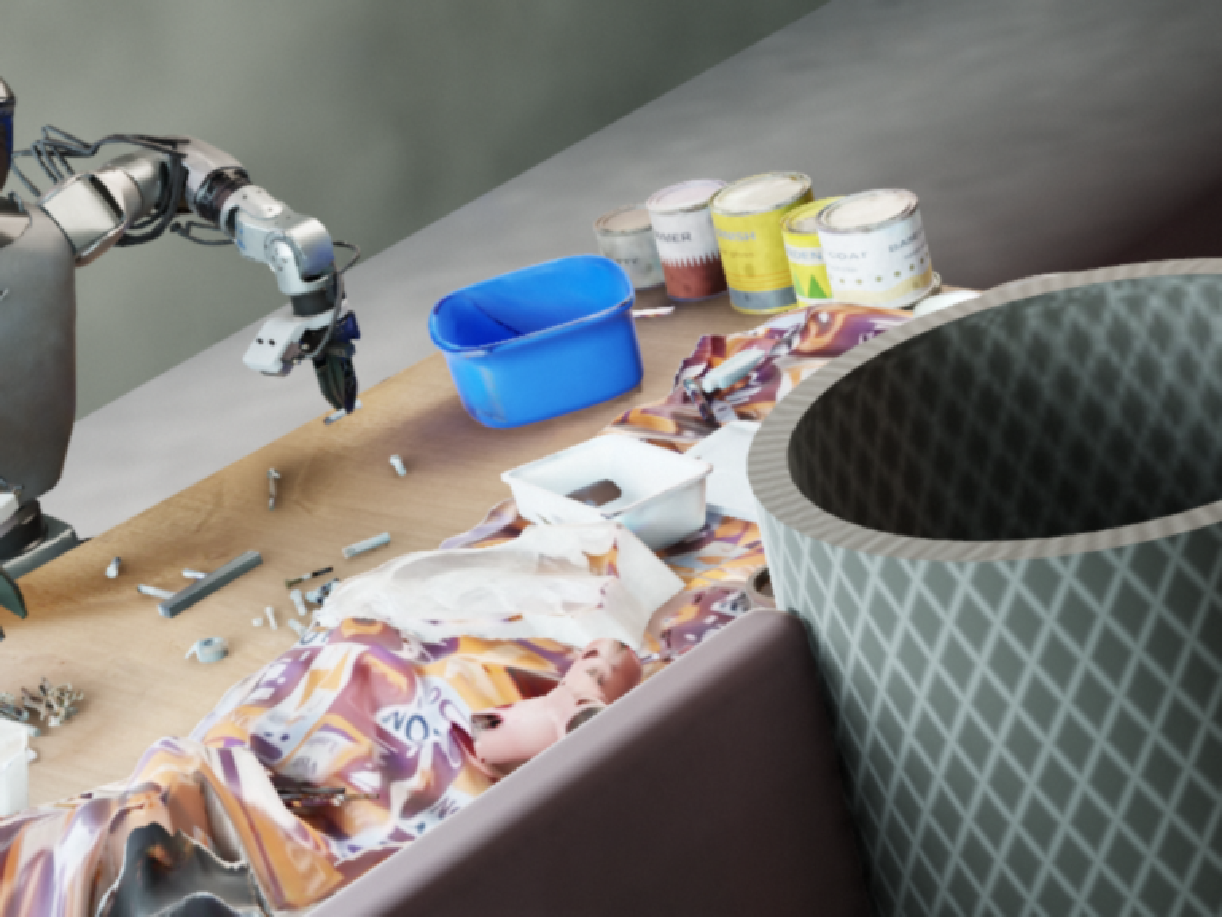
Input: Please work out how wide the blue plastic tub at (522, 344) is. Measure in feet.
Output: 0.6 feet.
